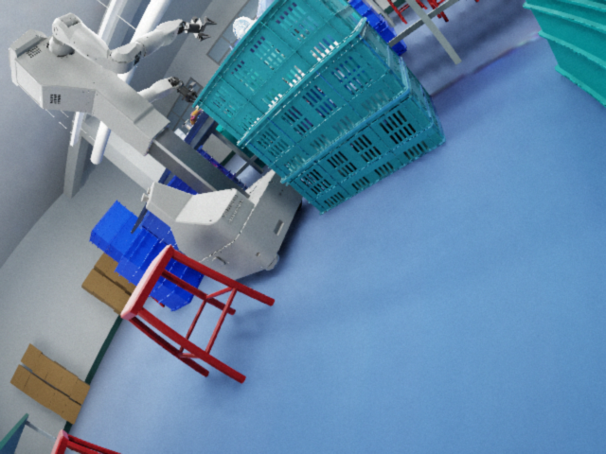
Camera-to-green crate seen at 342,21 range? Answer in a sentence.

The range from the camera to the green crate seen at 342,21 is 739 millimeters.

Camera-to-point at 575,214 range? Answer in a sentence.

The range from the camera to the point at 575,214 is 424 millimeters.

Camera-to-point at 358,192 range? Answer in a sentence.

The range from the camera to the point at 358,192 is 1175 millimeters.

Camera-to-point at 331,89 range? Answer in a sentence.

The range from the camera to the point at 331,89 is 905 millimeters.

Camera-to-point at 117,119 range? Answer in a sentence.

The range from the camera to the point at 117,119 is 1170 millimeters.

